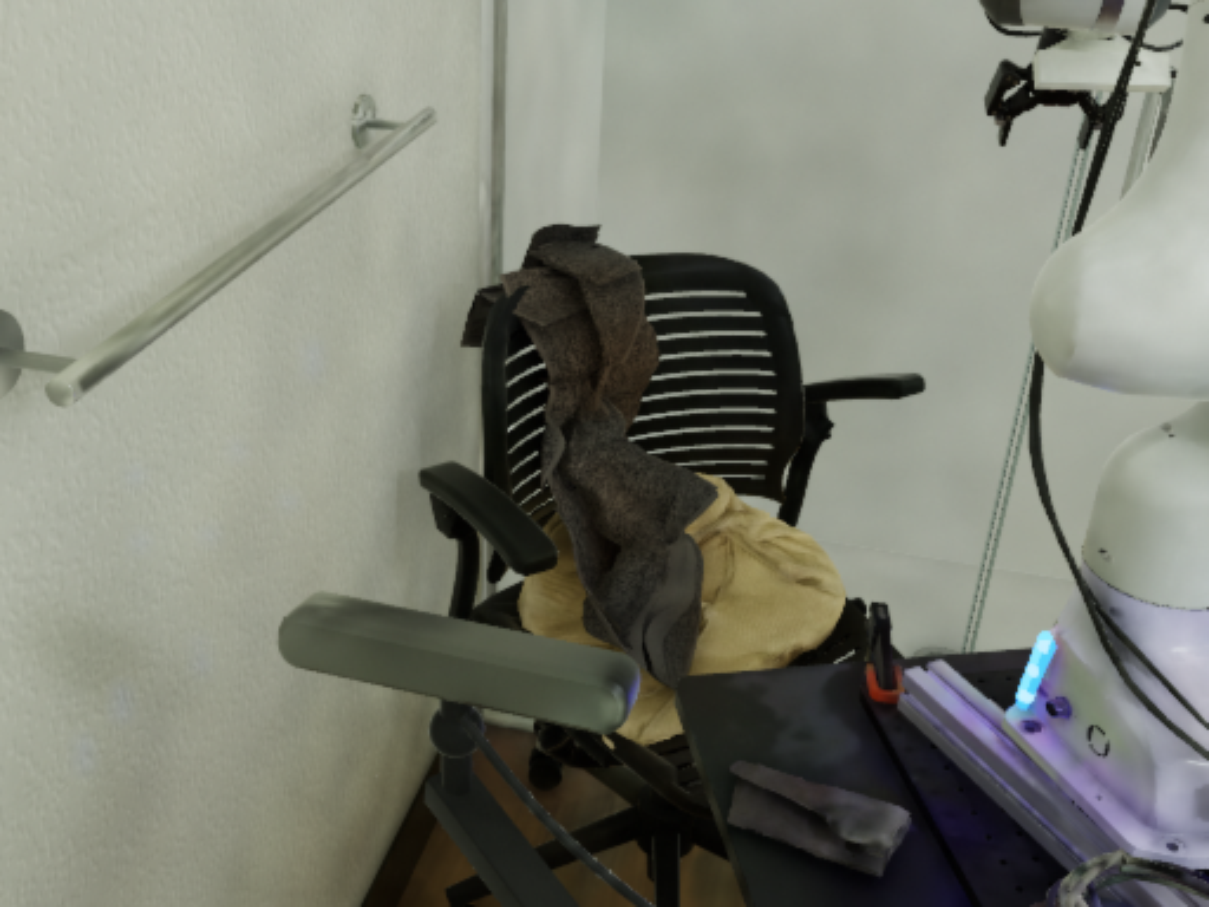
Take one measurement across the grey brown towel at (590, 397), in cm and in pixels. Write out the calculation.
Real size ~ 50.9 cm
Opposite edges: (526, 250), (696, 639)
Apparent size = sqrt((696 - 526)**2 + (639 - 250)**2) = 425 px
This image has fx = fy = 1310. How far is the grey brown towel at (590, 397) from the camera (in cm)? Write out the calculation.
Distance from the camera = focal length * real size / apparent size = 1310 * 50.9 / 425 = 156.9 cm
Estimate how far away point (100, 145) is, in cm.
88.1
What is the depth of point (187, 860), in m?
1.18
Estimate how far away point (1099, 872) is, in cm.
83.4
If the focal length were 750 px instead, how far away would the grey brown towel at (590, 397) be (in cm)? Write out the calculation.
Distance from the camera = focal length * real size / apparent size = 750 * 50.9 / 425 = 89.8 cm
